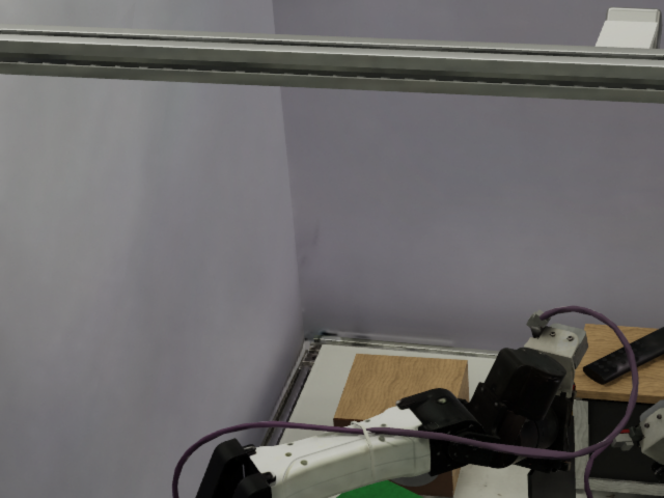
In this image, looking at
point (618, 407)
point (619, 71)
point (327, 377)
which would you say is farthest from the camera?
point (327, 377)

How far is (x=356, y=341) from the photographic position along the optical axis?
3016 mm

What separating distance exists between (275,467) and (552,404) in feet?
1.16

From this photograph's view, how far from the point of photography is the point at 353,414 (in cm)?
263.6

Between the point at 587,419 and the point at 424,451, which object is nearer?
the point at 424,451

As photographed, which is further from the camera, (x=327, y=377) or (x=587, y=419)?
(x=327, y=377)

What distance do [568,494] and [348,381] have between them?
0.42 metres

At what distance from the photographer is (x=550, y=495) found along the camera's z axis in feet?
7.64

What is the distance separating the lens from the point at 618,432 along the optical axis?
215.1 cm

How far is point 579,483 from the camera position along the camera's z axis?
263.9 cm

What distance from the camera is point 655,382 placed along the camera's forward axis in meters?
2.57

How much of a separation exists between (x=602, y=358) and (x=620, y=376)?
3.3cm

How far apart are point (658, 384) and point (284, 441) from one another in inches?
20.73

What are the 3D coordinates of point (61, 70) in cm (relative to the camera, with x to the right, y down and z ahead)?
(-20.7, -13.7, 158.7)

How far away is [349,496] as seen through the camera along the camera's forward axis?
8.038 feet

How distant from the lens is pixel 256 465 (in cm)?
204.8

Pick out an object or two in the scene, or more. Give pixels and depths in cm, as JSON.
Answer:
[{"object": "black remote control", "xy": [613, 361], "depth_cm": 258.7}]

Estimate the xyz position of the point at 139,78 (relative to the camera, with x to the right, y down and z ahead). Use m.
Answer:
(-0.147, -0.130, 1.575)
